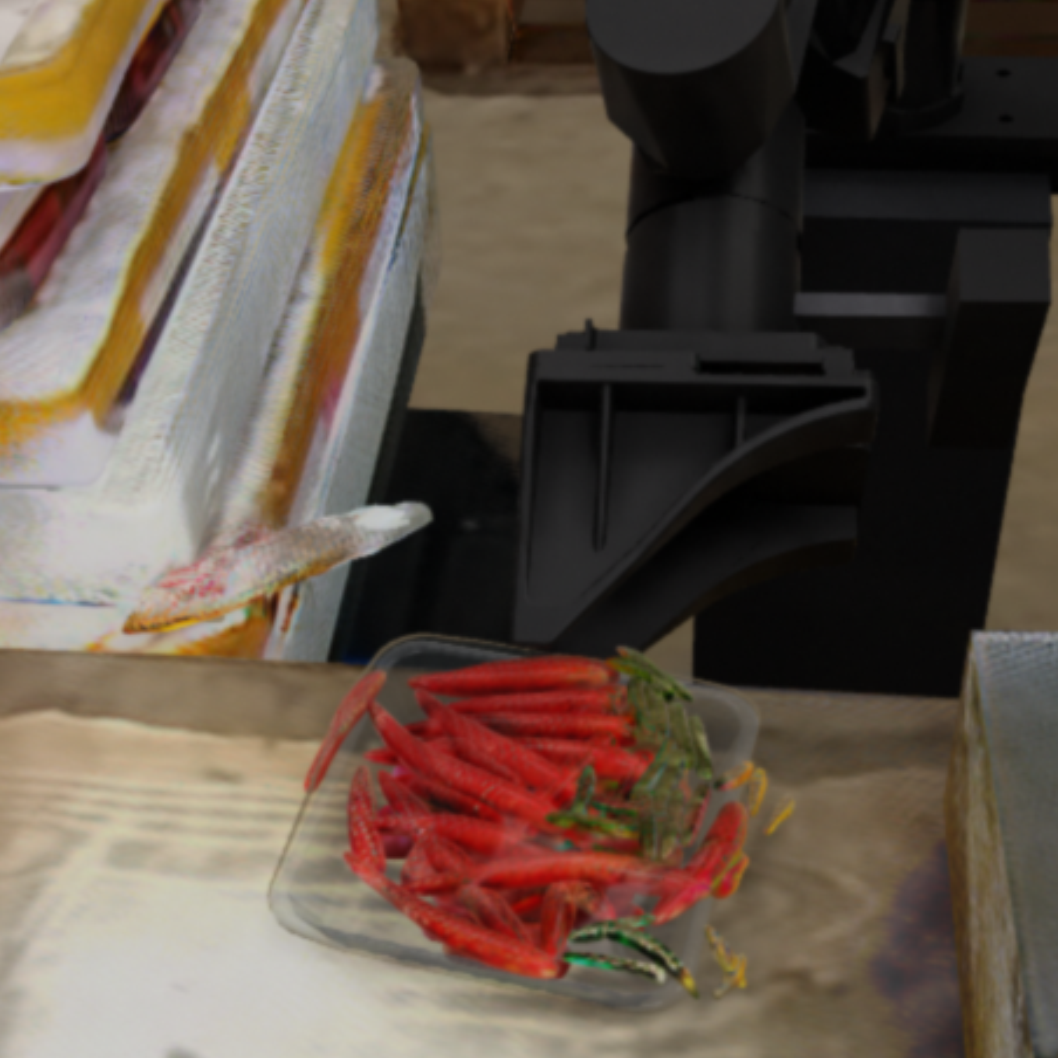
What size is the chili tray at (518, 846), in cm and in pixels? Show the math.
Real span ≈ 13.0 cm
Edge pixels: (314, 761), (748, 859)
Span in pixels = sqrt((748 - 314)^2 + (859 - 761)^2) = 445 px
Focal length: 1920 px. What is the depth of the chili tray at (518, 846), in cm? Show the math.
Distance = focal length * real span / span in pixels = 1920 * 13.0 / 445 = 56.1 cm
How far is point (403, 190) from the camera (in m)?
0.940
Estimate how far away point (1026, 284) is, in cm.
55.5
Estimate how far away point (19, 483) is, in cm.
65.4
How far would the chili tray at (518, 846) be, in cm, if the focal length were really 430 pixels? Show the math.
Distance = focal length * real span / span in pixels = 430 * 13.0 / 445 = 12.6 cm
